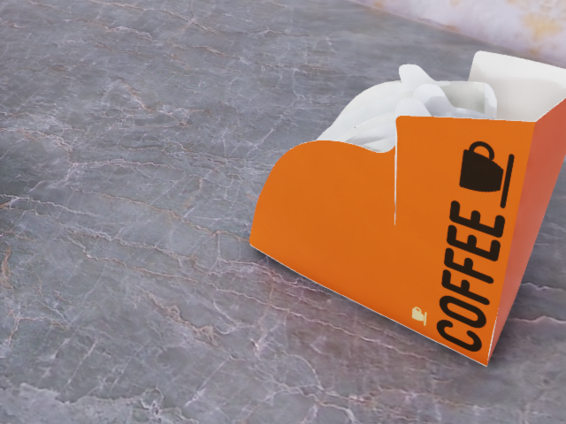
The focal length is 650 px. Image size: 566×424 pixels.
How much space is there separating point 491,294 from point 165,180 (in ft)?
0.721

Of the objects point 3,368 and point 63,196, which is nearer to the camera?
point 3,368

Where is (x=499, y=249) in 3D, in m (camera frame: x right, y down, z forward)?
(0.091, 0.016, 0.276)

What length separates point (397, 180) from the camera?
0.930ft

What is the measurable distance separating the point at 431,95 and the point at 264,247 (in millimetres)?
129

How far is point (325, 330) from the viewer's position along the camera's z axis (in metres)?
0.333

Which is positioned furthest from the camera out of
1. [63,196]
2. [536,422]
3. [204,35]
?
[204,35]

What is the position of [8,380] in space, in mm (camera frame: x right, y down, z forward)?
(-134, 82, 319)

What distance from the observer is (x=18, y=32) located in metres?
0.567

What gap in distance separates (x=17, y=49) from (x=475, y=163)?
43.0 cm

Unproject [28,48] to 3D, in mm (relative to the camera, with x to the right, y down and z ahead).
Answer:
(-213, -137, 547)

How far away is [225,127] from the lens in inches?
18.03

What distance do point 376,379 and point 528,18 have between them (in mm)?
334

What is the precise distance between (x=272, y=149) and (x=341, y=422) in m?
0.200

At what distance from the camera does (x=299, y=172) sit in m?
0.312

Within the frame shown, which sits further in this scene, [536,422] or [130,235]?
[130,235]

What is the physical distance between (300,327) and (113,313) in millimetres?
99

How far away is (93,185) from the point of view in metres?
0.419

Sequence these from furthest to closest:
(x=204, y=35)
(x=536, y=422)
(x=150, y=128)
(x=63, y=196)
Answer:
(x=204, y=35)
(x=150, y=128)
(x=63, y=196)
(x=536, y=422)

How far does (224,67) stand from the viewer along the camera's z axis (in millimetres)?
514

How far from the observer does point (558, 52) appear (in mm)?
507

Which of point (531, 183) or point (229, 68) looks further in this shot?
point (229, 68)

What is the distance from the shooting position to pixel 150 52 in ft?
1.752
